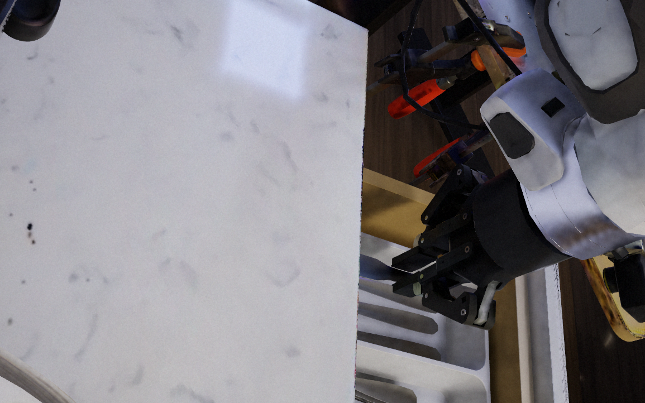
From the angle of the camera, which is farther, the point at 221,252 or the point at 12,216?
the point at 221,252

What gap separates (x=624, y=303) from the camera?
0.548 metres

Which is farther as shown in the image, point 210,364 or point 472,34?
point 472,34

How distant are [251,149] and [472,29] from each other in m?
0.302

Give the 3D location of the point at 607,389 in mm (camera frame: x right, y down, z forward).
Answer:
(724, 478, 2022)

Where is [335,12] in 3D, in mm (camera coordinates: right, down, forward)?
(16, -240, 1020)

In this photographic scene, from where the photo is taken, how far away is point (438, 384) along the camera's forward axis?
731 mm

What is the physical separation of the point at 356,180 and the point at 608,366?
172.2 cm

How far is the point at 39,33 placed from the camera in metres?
0.296

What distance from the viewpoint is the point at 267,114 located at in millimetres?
530

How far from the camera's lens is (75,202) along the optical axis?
17.09 inches

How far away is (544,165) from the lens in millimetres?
496

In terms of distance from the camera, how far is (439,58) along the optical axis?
2126 mm

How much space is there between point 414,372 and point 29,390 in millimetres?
617

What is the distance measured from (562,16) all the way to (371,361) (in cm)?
34.4

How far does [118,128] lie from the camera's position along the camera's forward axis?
465 mm

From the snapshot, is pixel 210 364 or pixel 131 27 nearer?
pixel 210 364
